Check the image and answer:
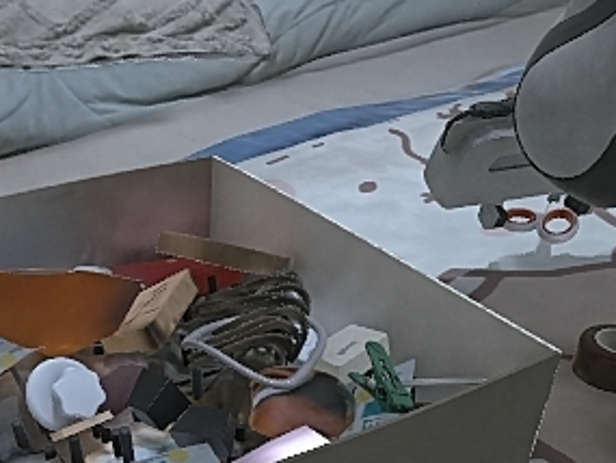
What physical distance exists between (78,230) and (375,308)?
0.741 ft

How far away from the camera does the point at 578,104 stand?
42.8cm

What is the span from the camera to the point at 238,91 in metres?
1.17

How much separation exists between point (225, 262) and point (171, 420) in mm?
135

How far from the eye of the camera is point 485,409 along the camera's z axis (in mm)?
393

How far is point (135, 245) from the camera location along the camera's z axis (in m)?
0.61

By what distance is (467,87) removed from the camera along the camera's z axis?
1.12m

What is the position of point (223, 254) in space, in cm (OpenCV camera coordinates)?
(-5.8, 1.6, 53.4)

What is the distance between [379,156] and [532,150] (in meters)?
0.46

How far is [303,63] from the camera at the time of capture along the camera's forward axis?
4.170 feet

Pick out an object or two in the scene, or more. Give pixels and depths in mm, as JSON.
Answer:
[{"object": "black block", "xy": [152, 392], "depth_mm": 426}]

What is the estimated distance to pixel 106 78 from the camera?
106.0 cm

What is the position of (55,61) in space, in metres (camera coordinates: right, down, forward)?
(-0.339, -0.230, 1.023)

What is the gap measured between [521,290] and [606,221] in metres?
0.16

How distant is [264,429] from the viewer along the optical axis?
0.41 metres
